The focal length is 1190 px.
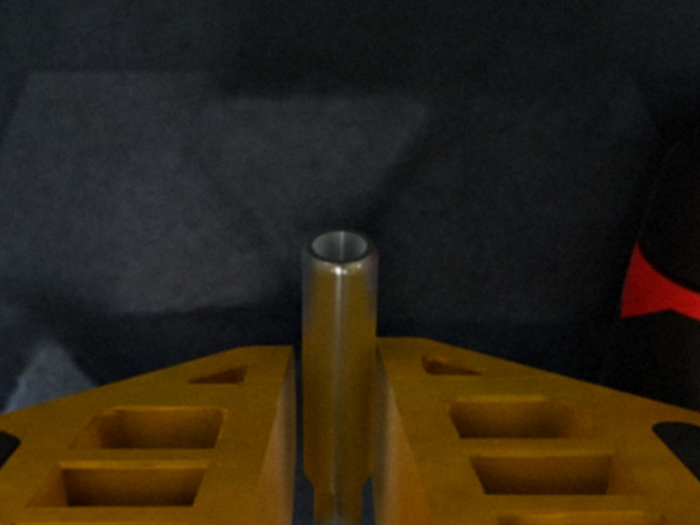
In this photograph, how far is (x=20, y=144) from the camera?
12.0 centimetres

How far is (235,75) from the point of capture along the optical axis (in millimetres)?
117

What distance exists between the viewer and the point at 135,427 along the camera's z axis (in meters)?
0.101

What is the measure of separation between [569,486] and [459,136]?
43 mm

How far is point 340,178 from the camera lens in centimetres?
12.3

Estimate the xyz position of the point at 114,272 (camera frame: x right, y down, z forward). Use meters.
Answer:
(-0.026, 0.001, 0.128)

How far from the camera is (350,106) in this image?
11.9 cm

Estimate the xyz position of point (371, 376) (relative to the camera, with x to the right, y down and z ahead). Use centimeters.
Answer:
(0.2, 1.1, 11.1)

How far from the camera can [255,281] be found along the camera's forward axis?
0.426 feet

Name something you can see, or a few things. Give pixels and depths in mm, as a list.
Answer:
- silver rod (338,389): 109 mm

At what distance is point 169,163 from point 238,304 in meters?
0.019

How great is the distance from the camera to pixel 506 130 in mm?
121

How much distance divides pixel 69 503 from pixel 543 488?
1.41 inches

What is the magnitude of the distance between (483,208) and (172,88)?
35mm

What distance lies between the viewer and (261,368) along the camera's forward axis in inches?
4.36
